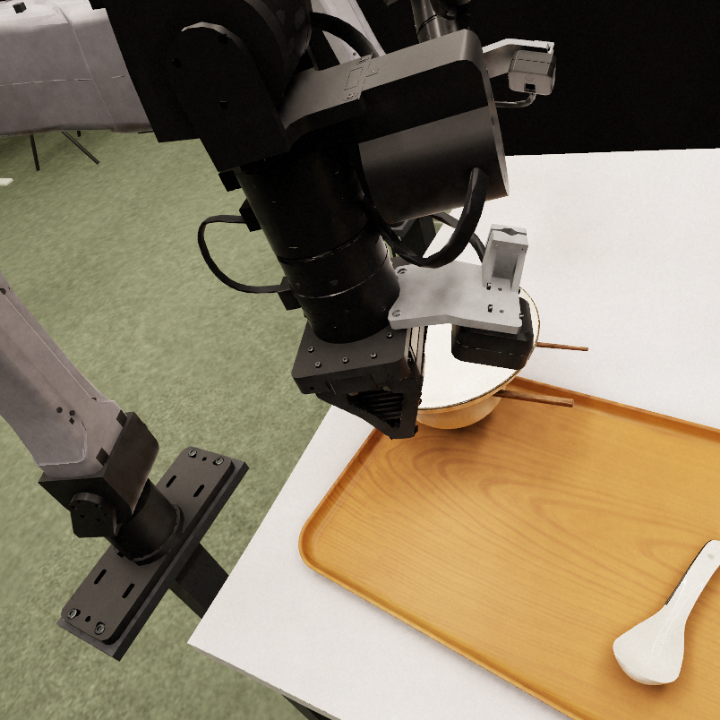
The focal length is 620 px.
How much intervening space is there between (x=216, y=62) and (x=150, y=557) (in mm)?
469

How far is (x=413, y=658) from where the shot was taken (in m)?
0.475

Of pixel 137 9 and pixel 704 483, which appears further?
pixel 704 483

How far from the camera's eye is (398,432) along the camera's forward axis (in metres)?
0.410

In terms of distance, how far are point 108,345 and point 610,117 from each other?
166.0 cm

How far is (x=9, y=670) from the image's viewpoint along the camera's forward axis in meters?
1.291

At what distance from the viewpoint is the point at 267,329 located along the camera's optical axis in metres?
1.894

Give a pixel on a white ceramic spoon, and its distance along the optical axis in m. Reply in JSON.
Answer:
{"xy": [653, 637], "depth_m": 0.433}

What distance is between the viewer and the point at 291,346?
1803mm

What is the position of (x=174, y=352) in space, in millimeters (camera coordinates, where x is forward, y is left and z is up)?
(1941, 582, 24)

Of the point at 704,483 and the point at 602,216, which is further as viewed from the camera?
the point at 602,216

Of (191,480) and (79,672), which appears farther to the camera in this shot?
(79,672)

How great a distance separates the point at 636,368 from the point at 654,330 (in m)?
0.055

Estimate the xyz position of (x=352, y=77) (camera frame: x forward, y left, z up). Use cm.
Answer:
(27.6, 0.3, 12.5)

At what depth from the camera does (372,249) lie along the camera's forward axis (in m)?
0.321

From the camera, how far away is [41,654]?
4.258ft

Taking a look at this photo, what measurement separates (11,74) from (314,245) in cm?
14.9

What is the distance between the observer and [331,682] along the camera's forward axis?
1.571ft
